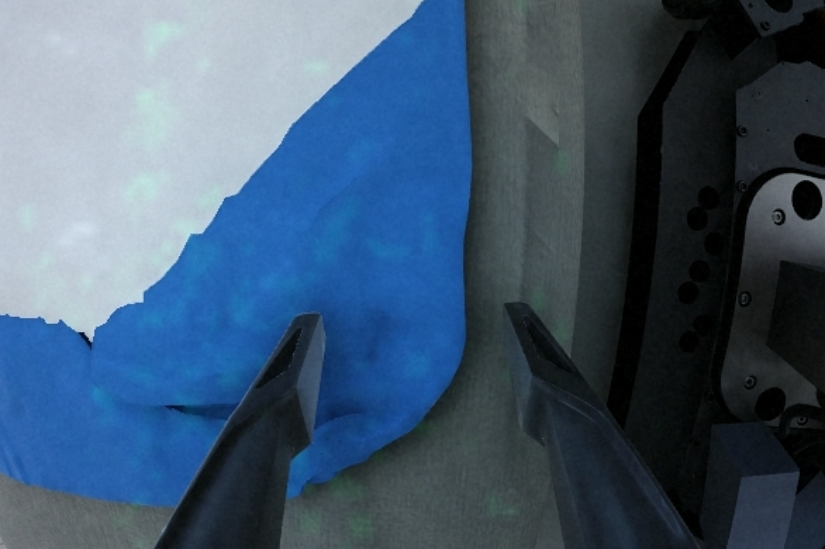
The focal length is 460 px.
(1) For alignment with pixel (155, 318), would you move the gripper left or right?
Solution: Left.
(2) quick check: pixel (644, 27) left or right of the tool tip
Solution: Right.
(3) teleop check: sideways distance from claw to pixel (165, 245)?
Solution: Left: 6.9 centimetres.
